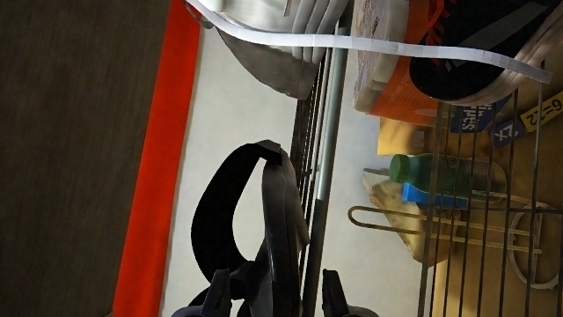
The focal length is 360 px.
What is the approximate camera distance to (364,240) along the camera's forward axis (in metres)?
0.906

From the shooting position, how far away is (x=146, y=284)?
2.836 ft

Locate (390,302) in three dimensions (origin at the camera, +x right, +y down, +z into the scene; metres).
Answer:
(0.270, 0.357, 0.901)

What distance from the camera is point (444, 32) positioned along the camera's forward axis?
32.3 centimetres

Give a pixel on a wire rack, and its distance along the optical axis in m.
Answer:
[379,227], 0.549 m

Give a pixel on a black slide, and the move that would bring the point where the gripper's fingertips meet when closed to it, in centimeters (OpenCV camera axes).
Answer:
[215, 222], offset (-5.8, -0.2, 15.9)

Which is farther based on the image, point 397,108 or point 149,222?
point 149,222

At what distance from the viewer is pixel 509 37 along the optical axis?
290 millimetres

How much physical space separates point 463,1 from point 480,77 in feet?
0.268

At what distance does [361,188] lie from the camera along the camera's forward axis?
0.914 metres

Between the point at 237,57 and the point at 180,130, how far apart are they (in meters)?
0.636

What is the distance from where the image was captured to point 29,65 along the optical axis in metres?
0.242

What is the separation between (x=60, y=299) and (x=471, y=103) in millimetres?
441

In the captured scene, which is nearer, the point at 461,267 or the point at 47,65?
the point at 47,65

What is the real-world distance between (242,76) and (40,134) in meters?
0.682

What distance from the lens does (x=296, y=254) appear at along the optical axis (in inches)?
6.61

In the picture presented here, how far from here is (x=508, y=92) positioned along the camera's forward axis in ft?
1.108

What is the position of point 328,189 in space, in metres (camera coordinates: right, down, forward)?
(0.026, 0.017, 0.197)
